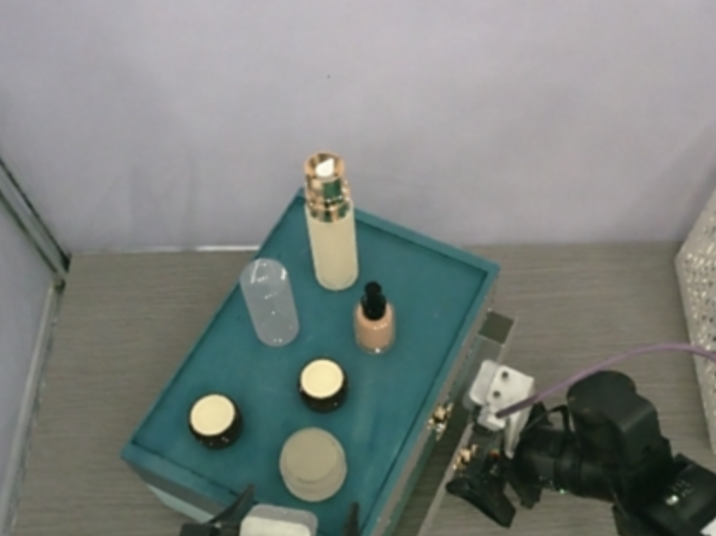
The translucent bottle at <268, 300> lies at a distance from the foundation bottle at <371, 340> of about 10.4 cm.
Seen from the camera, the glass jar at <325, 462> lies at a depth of 63.5 cm.
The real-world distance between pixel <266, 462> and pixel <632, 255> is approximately 55.1 cm.
